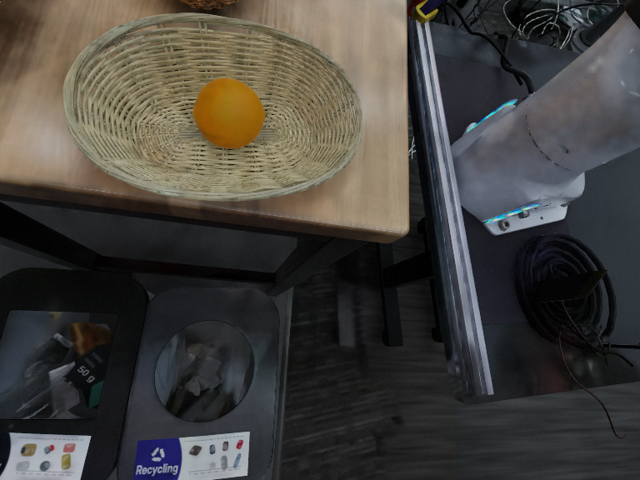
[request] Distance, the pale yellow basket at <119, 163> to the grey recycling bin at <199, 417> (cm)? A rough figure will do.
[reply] Around 84 cm.
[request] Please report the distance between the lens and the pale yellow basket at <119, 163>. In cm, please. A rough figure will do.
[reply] Around 25 cm.
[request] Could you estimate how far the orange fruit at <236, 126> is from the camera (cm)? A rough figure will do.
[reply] Around 27 cm.
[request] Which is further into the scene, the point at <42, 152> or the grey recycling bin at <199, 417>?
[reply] The grey recycling bin at <199, 417>.
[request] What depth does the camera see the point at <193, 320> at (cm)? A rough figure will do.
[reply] Around 68 cm.
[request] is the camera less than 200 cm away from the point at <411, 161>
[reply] Yes.
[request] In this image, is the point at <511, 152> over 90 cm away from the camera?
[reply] No.
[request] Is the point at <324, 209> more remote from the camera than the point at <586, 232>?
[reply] No.
